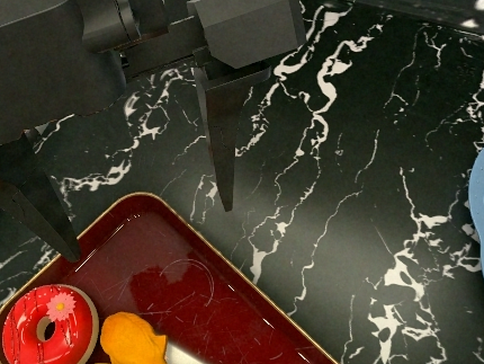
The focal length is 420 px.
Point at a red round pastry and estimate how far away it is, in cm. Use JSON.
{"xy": [20, 322], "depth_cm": 30.1}
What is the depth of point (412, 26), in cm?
39.5
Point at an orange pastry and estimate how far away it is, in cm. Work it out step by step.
Location: (122, 343)
Edges: (110, 357), (167, 341)
Size in pixels = √((167 − 110)² + (357 − 341)²) = 59 px
Physical size ≈ 4.1 cm
Depth = focal length × physical size ÷ size in pixels = 420 × 4.1 ÷ 59 = 29.2 cm
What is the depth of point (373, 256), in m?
0.309
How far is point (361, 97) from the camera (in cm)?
37.1
